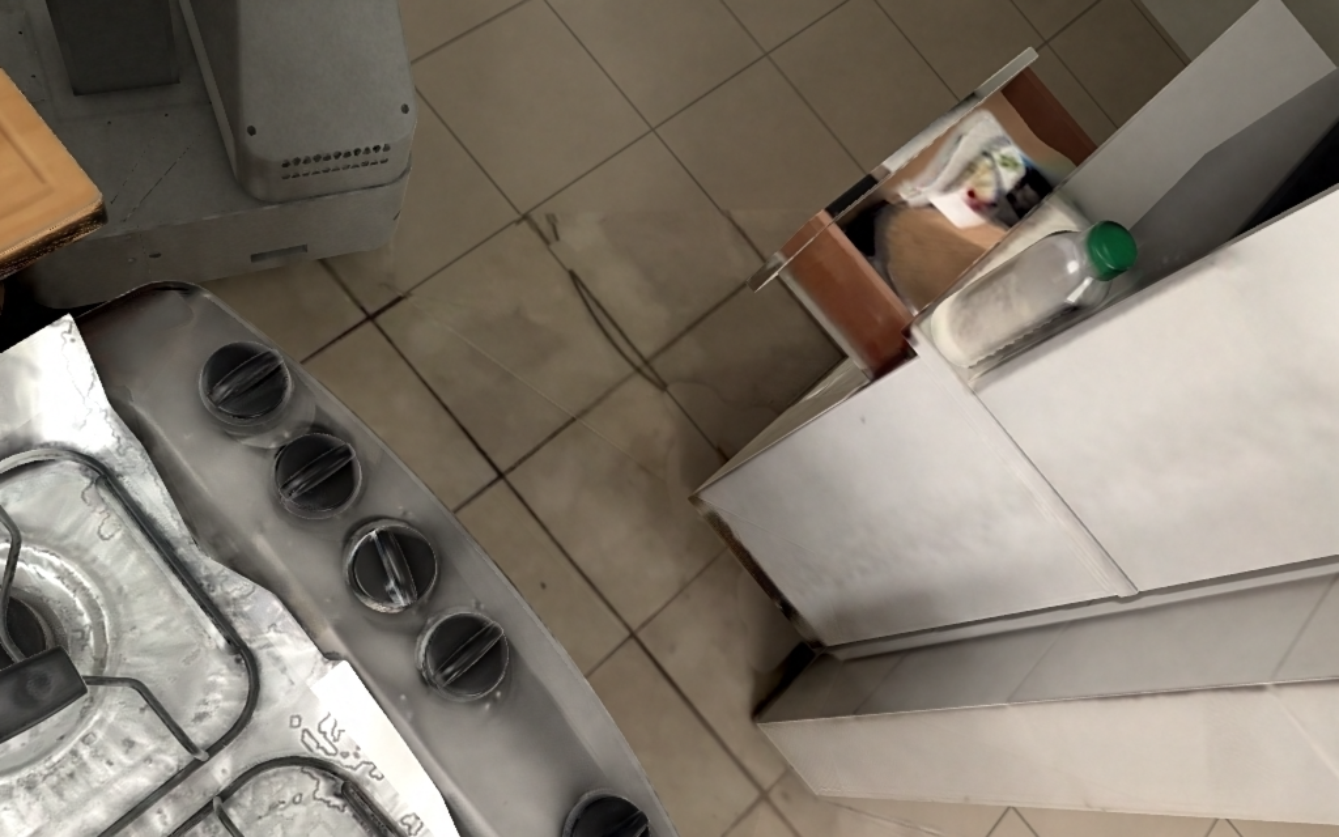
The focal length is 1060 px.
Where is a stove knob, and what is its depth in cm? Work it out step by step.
Position in the image: (237, 382)
Edge pixels: (245, 341), (245, 426)
Size in the image = 426 - 341 = 85 px
True size ≈ 5.0 cm
Distance from the camera = focal length * true size / size in the image = 1060 * 5.0 / 85 = 62.4 cm
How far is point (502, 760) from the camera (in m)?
0.629
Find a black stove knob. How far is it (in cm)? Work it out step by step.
Position in the image: (391, 570)
Edge pixels: (347, 568), (436, 568)
Size in the image = 436 - 347 = 89 px
True size ≈ 5.1 cm
Distance from the camera = focal length * true size / size in the image = 1060 * 5.1 / 89 = 60.7 cm
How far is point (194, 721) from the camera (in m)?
0.572
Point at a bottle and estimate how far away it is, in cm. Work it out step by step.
Position in the image: (1066, 258)
Edge pixels: (1015, 255), (1053, 329)
Size in the image = sqrt((1053 - 1015)^2 + (329 - 255)^2) = 83 px
True size ≈ 7.3 cm
Distance from the camera = focal length * true size / size in the image = 1060 * 7.3 / 83 = 93.2 cm
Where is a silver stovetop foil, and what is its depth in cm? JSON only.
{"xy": [341, 699], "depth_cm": 59.2}
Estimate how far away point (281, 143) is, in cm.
124.3
